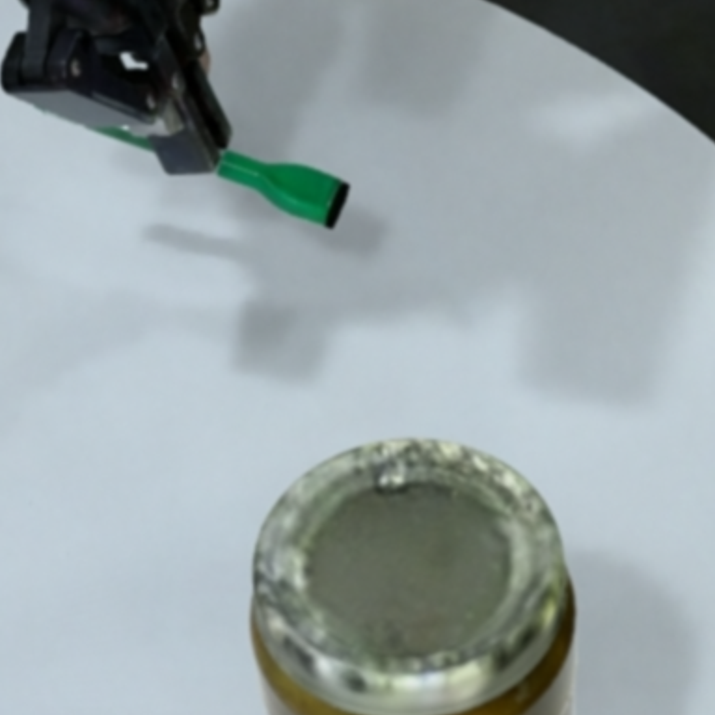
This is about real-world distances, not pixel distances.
| the spot at pixel <607, 306> to the spot at pixel <706, 183> dist | 3.0 inches |
| spatial distance the spot at pixel <287, 520> to the spot at pixel <695, 619> | 8.3 inches |
| the spot at pixel <706, 183> distance to camera | 36.1 inches |
| the spot at pixel <310, 479> distance from the spot at pixel <505, 129> | 13.7 inches |
| depth to the spot at pixel <360, 596> | 23.8 inches |
| deeper of the spot at pixel <310, 479> and the spot at pixel <505, 129> | the spot at pixel <505, 129> |
| more distant: the spot at pixel <695, 619> or the spot at pixel <287, 520> | the spot at pixel <695, 619> |
